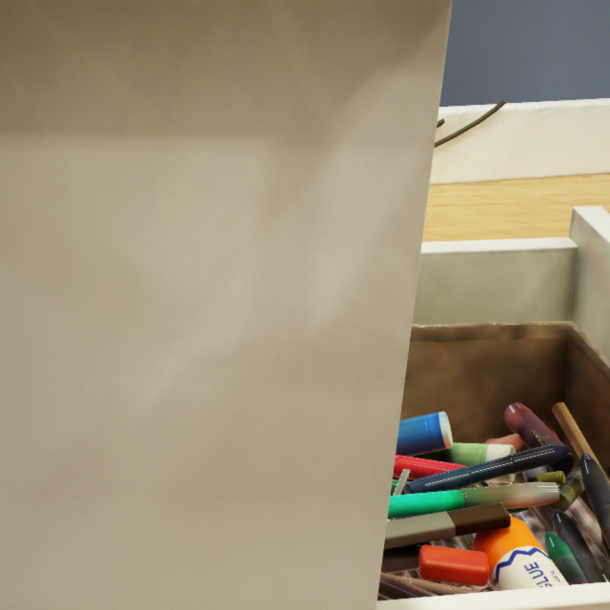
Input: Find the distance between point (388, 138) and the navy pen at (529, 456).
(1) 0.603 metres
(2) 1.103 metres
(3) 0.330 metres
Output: 3
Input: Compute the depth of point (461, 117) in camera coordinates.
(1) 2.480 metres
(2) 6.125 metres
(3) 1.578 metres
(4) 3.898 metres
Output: 1
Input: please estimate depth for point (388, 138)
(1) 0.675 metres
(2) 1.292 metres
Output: 1
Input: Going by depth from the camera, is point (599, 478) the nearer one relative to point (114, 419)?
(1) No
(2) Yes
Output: 1
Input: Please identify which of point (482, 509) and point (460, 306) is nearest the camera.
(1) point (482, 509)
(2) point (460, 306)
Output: 1
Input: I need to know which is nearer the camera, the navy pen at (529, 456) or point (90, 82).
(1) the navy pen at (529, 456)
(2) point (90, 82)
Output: 2
